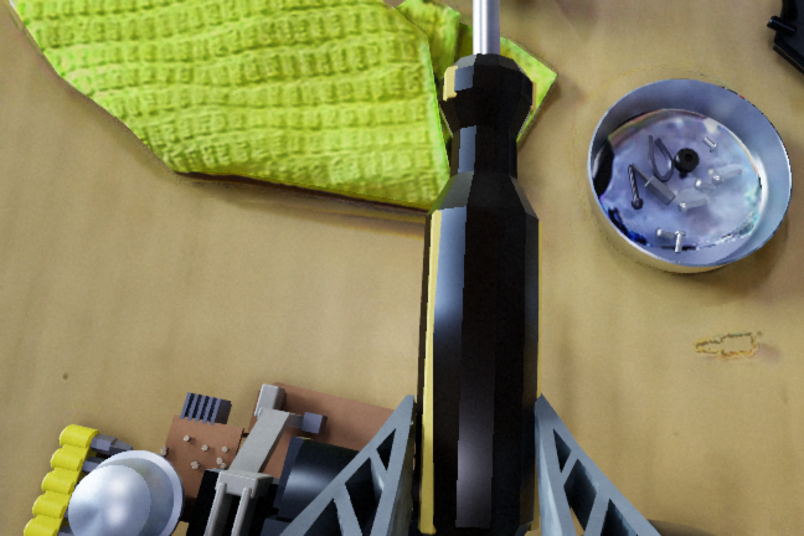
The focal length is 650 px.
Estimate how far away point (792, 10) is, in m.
0.31
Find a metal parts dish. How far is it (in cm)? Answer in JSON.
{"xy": [745, 137], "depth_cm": 29.9}
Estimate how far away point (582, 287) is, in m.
0.28
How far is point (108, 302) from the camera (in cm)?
27.8
